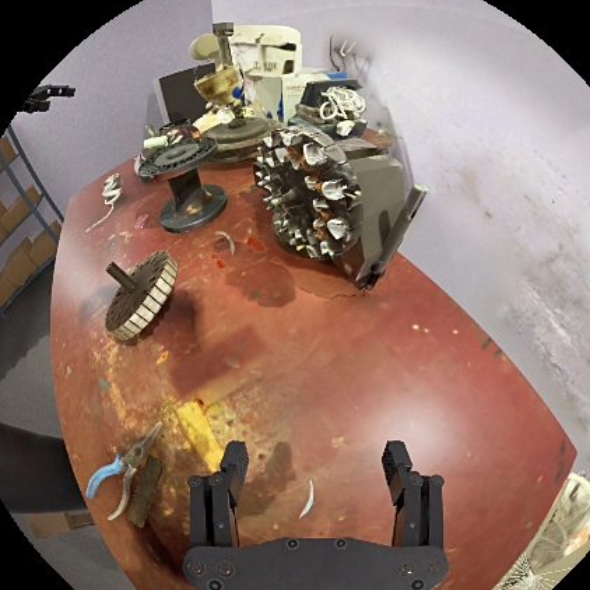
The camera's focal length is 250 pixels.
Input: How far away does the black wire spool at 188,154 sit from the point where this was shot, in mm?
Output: It's about 327 mm away.
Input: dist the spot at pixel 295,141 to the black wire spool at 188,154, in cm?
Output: Roughly 26.3 cm in a straight line.
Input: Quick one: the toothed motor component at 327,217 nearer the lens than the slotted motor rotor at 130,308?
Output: yes
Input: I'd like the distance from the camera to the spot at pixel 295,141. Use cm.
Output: Looks like 15.9 cm.
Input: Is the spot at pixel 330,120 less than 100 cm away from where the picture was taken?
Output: yes
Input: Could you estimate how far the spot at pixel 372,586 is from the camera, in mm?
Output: About 34 mm.
